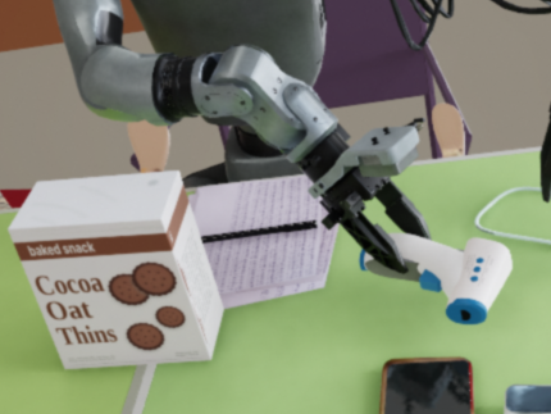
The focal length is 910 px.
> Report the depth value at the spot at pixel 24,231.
78.2 cm
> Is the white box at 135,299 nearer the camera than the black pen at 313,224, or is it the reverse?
the white box
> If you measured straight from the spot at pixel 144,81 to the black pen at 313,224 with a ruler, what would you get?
24.8 cm
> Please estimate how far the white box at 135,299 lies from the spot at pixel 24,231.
11.1 cm
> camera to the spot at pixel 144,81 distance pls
85.2 cm
